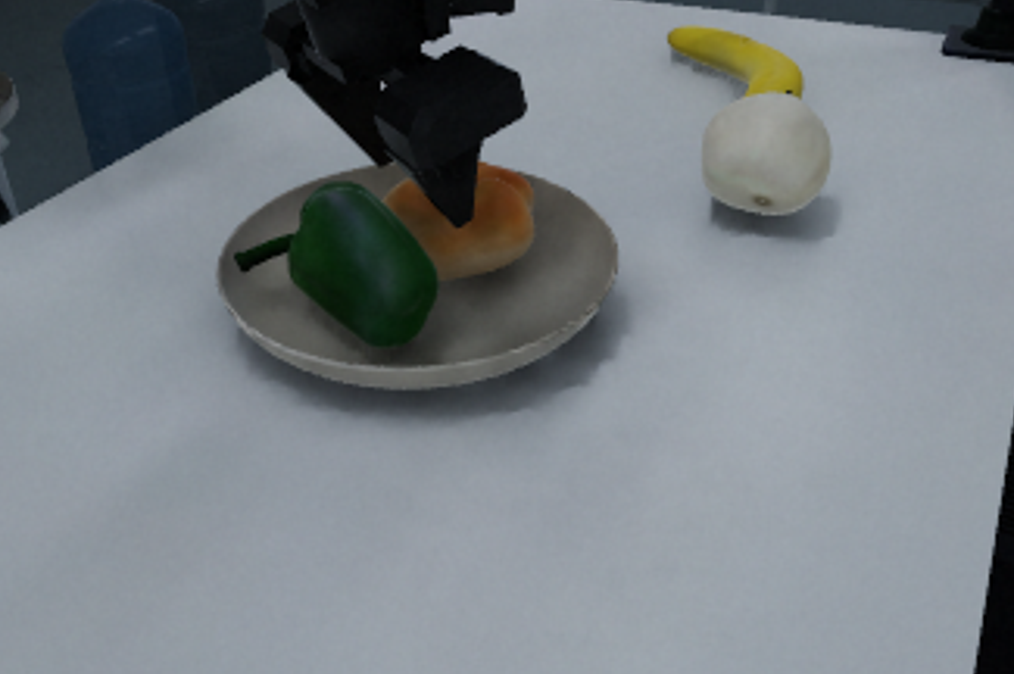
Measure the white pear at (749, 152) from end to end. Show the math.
True size ≈ 7.3 cm
Endpoints: (702, 152), (832, 152)
Size in pixels = 832 - 702 = 130 px
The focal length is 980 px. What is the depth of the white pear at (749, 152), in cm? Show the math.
Distance from the camera = focal length * true size / size in pixels = 980 * 7.3 / 130 = 55.0 cm
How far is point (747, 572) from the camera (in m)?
0.388
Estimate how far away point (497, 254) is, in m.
0.554
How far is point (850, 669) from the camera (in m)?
0.349
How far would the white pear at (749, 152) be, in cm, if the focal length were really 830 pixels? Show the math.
Distance from the camera = focal length * true size / size in pixels = 830 * 7.3 / 130 = 46.6 cm
